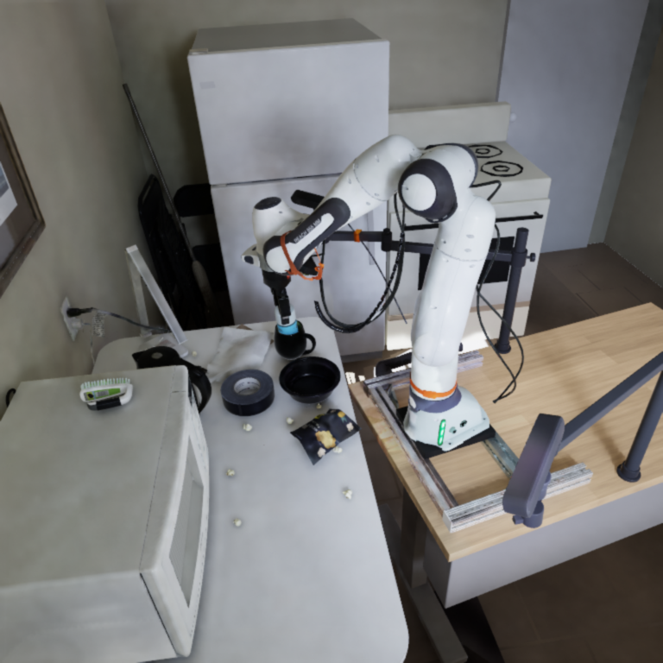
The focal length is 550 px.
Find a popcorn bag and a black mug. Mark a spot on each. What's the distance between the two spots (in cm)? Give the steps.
Popcorn bag: pixel (315, 446), depth ≈ 142.8 cm
Black mug: pixel (293, 349), depth ≈ 174.1 cm
Offset in the image plane ≈ 25.3 cm
Depth offset = 174.1 − 142.8 = 31.3 cm
Straight-line distance = √(offset in the image plane² + depth offset²) = √(25.3² + 31.3²) = 40.2 cm
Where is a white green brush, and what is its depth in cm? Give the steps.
Pixel: (110, 390)
Edges: (81, 398), (131, 389)
Size in pixels = √((131 − 81)² + (398 − 389)²) = 51 px
Actual size ≈ 10.5 cm
Depth = focal length × actual size ÷ size in pixels = 550 × 10.5 ÷ 51 = 113.2 cm
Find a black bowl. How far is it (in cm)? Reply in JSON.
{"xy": [302, 384], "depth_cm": 168.7}
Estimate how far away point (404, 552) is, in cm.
177.1
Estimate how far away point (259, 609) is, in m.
1.14
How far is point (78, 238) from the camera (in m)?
1.85
